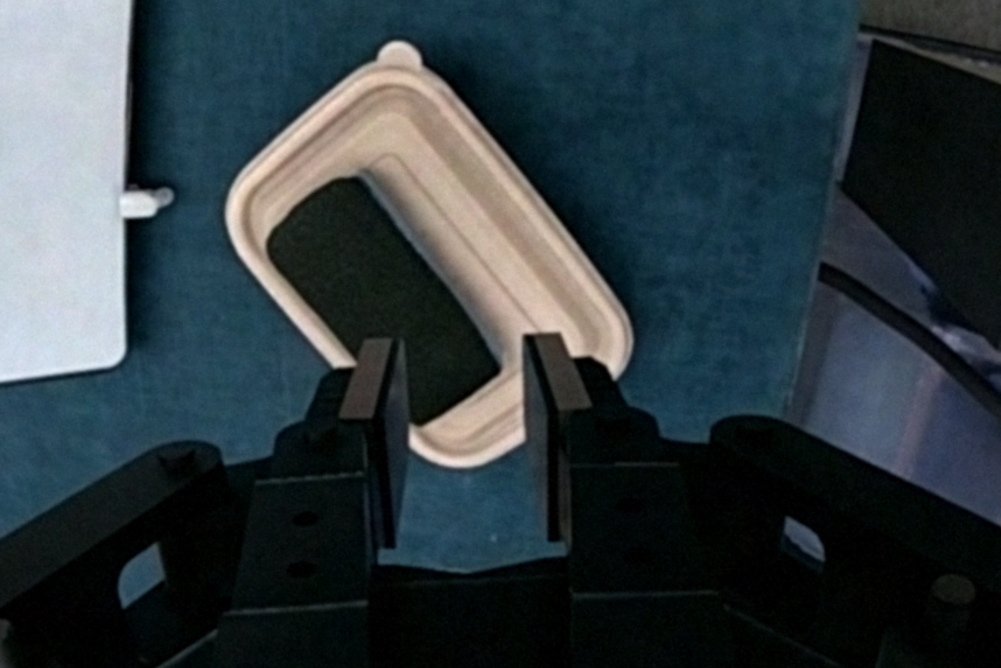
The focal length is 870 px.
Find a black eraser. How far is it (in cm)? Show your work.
Pixel: (321, 257)
Edge pixels: (305, 196), (462, 402)
Apparent size = √((462 - 305)² + (402 - 196)²) = 259 px
Actual size ≈ 11.3 cm
Depth = focal length · actual size / apparent size = 870 · 11.3 / 259 = 38.0 cm
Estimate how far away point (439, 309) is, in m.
0.366
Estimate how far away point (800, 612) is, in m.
0.102
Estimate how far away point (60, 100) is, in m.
0.375
